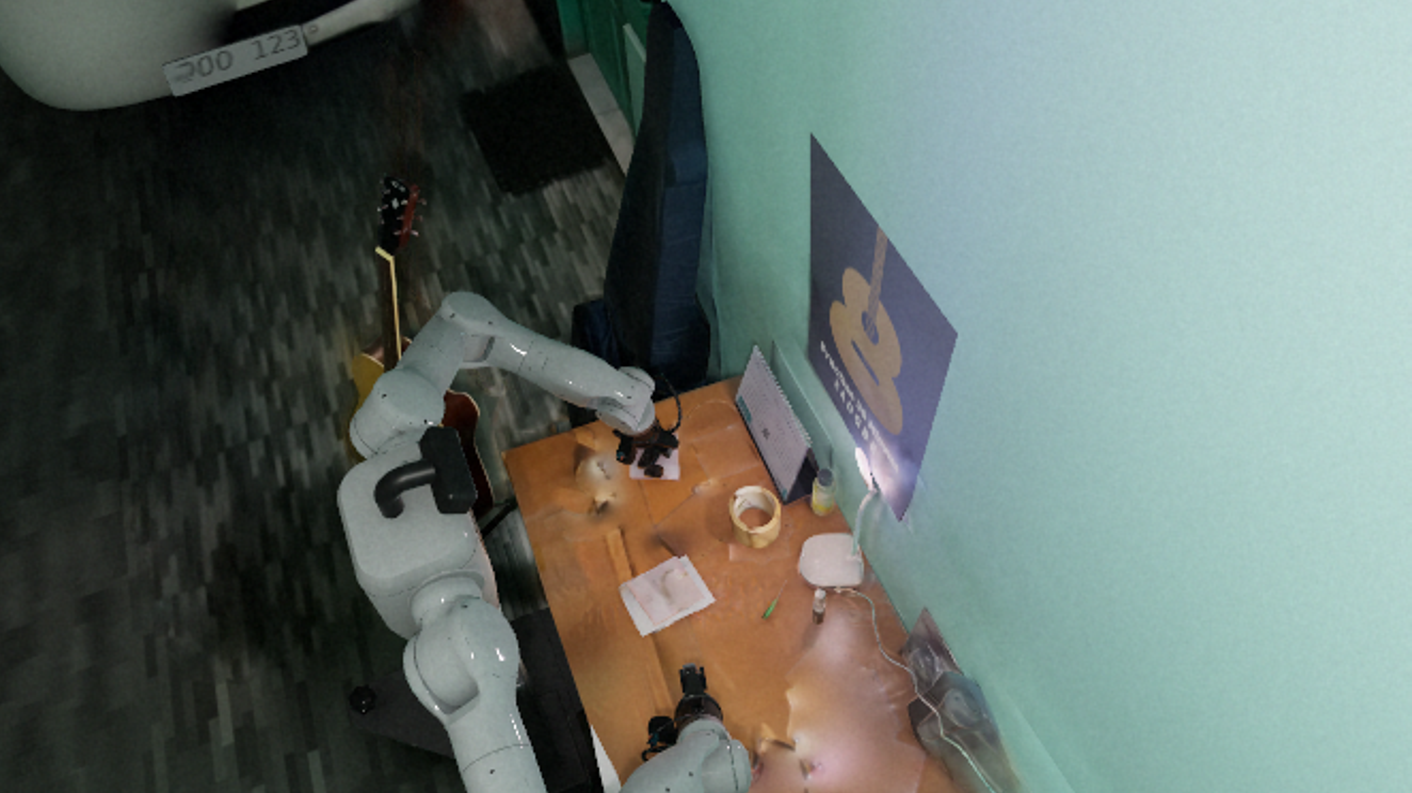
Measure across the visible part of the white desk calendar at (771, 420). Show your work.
True size ≈ 26.4 cm
Endpoints: (746, 370), (808, 494)
Size in pixels = √((808 − 746)² + (494 − 370)²) = 139 px
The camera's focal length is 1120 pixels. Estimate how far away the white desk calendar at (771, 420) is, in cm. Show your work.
Distance = focal length × true size / size in pixels = 1120 × 26.4 / 139 = 212.7 cm
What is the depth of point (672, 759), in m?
1.485
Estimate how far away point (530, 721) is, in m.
2.120
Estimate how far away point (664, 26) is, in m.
2.041
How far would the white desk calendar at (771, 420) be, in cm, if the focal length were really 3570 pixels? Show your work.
Distance = focal length × true size / size in pixels = 3570 × 26.4 / 139 = 678.0 cm
